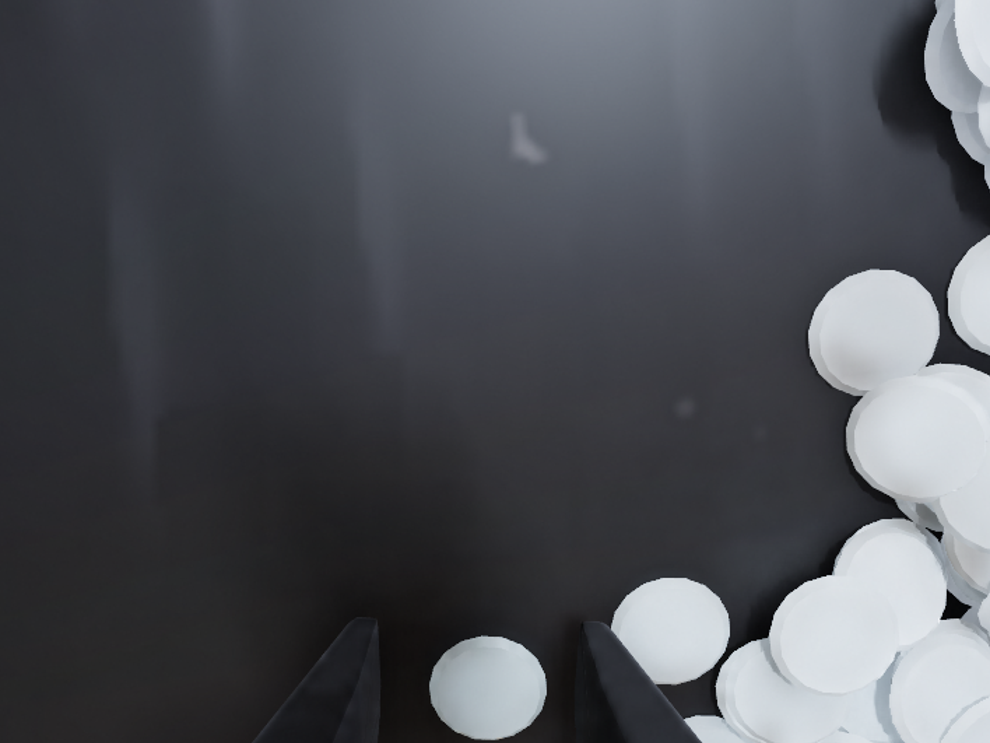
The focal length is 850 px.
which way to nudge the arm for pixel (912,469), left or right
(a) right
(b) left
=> (a)
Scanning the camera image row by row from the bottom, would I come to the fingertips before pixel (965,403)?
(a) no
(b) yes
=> (b)
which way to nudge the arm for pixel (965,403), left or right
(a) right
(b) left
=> (a)
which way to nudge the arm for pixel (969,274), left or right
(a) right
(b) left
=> (a)
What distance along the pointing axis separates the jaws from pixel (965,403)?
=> 8 millimetres
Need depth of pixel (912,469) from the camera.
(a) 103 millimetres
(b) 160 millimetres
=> (a)
